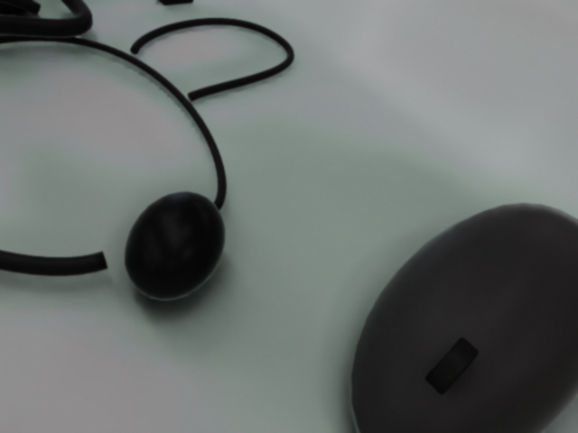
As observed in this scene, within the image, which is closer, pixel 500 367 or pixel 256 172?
pixel 500 367

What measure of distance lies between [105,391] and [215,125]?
0.432ft

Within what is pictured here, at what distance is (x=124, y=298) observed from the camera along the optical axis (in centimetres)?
14.6

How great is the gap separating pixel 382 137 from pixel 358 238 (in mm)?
77

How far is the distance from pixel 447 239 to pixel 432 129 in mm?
123

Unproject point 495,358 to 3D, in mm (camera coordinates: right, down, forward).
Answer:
(53, 37, 119)

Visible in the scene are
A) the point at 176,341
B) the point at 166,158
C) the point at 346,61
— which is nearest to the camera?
the point at 176,341

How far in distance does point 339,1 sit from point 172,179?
0.822 feet

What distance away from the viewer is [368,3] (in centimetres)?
37.4

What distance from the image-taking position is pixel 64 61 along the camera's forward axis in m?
0.233

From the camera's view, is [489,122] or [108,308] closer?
[108,308]

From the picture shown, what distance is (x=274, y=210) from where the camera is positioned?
7.35 inches

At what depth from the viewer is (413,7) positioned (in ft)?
1.265

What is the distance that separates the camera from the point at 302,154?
21.6 centimetres

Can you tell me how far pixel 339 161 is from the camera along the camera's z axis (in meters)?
0.218

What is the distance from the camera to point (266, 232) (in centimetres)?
17.8

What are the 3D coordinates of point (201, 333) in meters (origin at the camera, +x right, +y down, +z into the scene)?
(-0.027, 0.036, 0.143)
